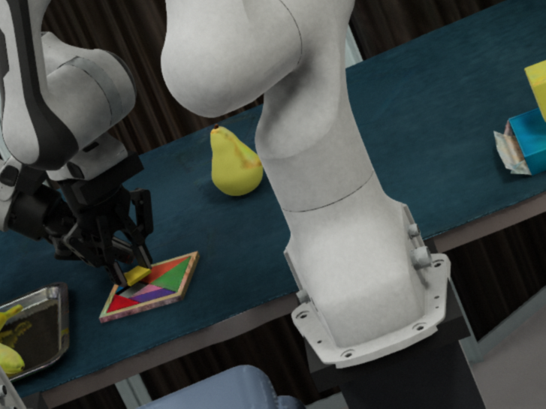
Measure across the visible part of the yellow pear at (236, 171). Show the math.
Real span: about 8.4 cm
Edges: (235, 136), (238, 195)
Apparent span = sqrt((238 - 235)^2 + (195 - 136)^2) = 59 px
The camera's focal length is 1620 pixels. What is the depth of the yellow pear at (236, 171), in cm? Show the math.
Distance from the camera = focal length * real span / apparent span = 1620 * 8.4 / 59 = 230.6 cm
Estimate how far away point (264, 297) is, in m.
1.97
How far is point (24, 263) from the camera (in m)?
2.42
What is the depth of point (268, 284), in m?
2.00
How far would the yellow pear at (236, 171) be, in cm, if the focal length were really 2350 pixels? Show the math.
Distance from the camera = focal length * real span / apparent span = 2350 * 8.4 / 59 = 334.6 cm
